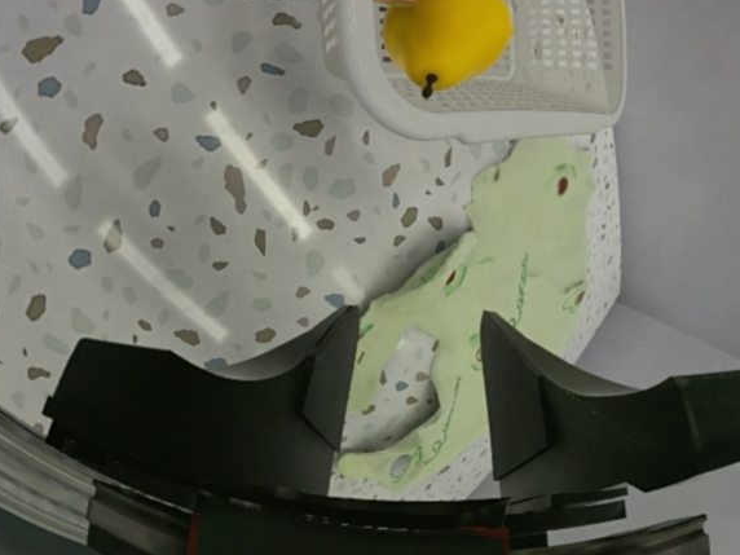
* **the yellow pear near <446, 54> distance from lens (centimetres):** 15.2
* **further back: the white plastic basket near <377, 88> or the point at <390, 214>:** point at <390, 214>
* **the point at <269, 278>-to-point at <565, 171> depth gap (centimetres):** 14.0
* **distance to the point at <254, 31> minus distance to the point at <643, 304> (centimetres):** -46.6
